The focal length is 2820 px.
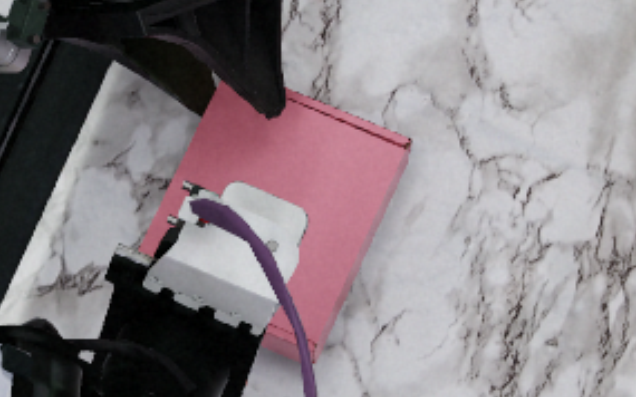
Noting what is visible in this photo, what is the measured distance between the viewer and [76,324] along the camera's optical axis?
1.469 m

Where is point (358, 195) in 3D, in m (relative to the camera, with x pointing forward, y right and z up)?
(1.466, 0.021, 0.002)

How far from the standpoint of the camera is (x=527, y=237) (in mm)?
1486

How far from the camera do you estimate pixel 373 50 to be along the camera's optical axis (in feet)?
4.992

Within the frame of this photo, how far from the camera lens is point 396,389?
1458mm

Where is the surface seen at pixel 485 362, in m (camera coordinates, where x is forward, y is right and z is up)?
(1.463, 0.087, -0.085)

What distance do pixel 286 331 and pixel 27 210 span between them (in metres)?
0.166

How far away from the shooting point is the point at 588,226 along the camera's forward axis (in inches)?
58.58

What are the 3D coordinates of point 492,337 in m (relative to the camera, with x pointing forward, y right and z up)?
(1.467, 0.090, -0.072)

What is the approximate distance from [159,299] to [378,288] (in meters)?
0.187

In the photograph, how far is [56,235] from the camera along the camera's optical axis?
1486 mm

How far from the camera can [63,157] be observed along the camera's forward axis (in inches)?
59.81

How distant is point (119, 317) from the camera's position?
134.0 cm

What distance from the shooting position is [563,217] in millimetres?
1490
